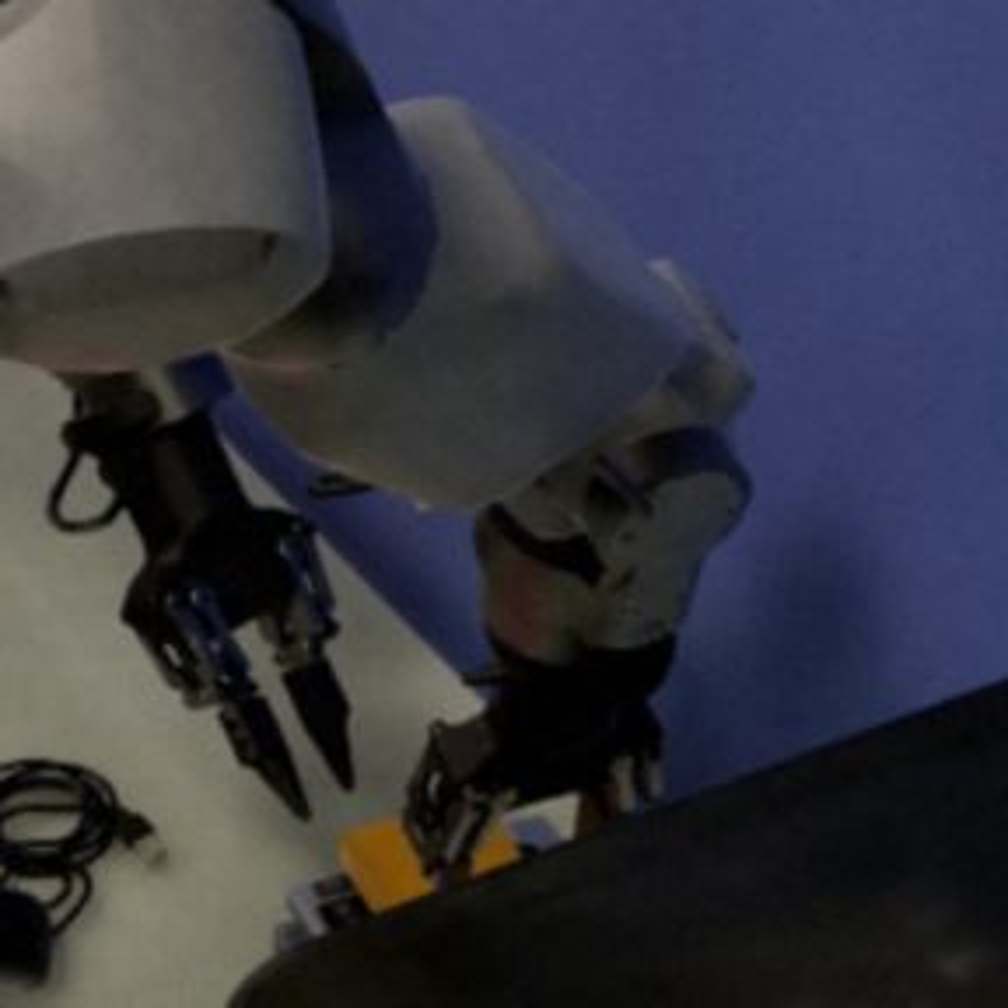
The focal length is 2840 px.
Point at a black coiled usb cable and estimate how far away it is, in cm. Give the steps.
Location: (134, 838)
Edge pixels: (0, 867), (111, 786)
Apparent size = √((111 - 0)² + (867 - 786)²) = 137 px
Physical size ≈ 6.9 cm
Depth = focal length · physical size / apparent size = 2840 · 6.9 / 137 = 143.0 cm
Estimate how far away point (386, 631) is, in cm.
152.7
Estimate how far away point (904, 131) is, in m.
1.025
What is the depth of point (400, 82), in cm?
138.9
